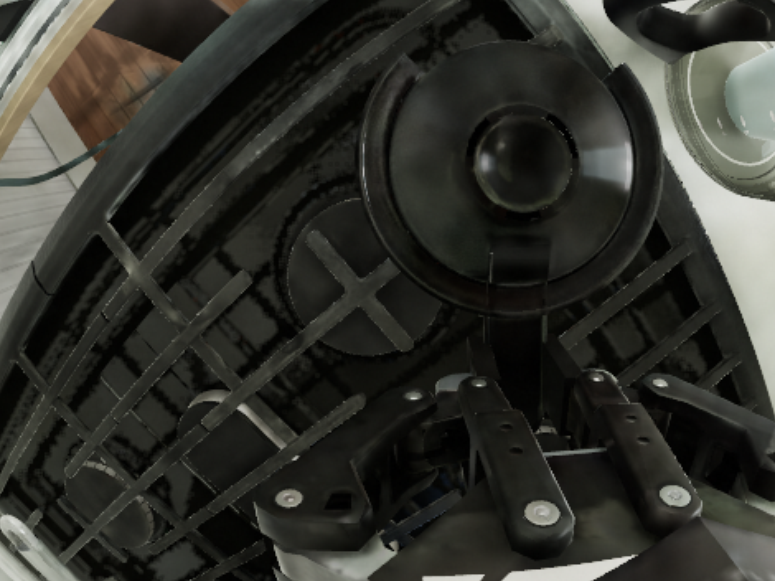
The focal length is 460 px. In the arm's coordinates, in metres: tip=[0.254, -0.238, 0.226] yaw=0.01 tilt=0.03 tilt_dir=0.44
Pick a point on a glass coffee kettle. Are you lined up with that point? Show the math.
Glass coffee kettle: pixel (728, 83)
Where the gripper would land: (464, 273)
Offset right in the picture ≈ 0.129 m
Offset up in the picture ≈ 0.127 m
Picture right, in the arm's axes = (cos(yaw), sin(yaw)) = (cos(0.01), sin(0.01)) = (1.000, 0.010)
Picture up, in the arm's axes = (-sin(yaw), cos(yaw)) = (-0.010, 1.000)
Move = offset right × picture right + offset up × picture up = 0.129 × (1.000, 0.010) + 0.127 × (-0.010, 1.000) = (0.128, 0.128) m
Target = tip + move = (0.254, -0.238) + (0.128, 0.128) = (0.382, -0.110) m
Length of the move = √(0.128² + 0.128²) = 0.181 m
Lined up (within 0.02 m)? 0.181 ≥ 0.02, so no
